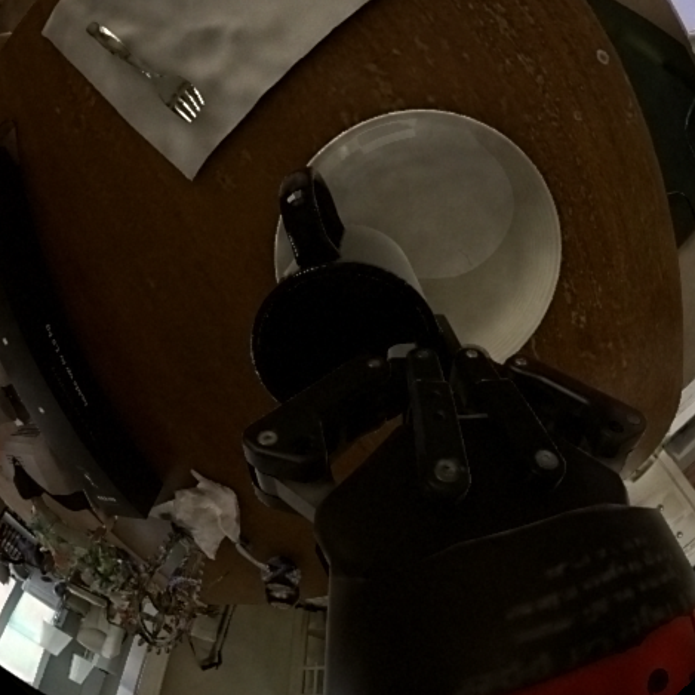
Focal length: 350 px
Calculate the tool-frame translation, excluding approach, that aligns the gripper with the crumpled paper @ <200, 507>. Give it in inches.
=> left 9.3 in / down 12.1 in
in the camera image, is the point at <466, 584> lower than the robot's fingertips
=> yes
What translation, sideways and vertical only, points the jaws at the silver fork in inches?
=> left 7.4 in / up 6.0 in
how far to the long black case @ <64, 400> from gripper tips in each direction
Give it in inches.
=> left 13.4 in / down 4.6 in / forward 1.9 in
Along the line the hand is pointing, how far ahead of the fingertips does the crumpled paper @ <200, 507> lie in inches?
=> 3.2 in
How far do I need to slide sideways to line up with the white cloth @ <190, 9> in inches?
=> left 6.7 in
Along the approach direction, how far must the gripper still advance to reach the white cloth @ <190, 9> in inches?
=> 4.5 in
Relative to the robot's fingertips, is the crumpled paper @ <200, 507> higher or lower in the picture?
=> lower
